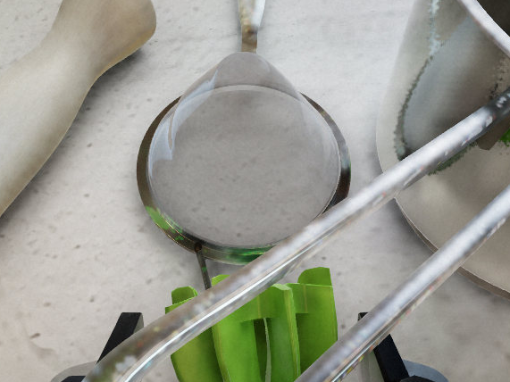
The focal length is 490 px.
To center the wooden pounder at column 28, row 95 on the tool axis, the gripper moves 0.09 m left and 0.07 m up.
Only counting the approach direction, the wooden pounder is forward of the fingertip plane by 0.06 m.
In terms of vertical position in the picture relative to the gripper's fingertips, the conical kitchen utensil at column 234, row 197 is further up.
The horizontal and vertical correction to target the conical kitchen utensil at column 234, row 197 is 0.01 m left and 0.04 m up.
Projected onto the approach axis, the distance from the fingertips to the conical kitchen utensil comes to 0.03 m.
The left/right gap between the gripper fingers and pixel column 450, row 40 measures 0.06 m right.
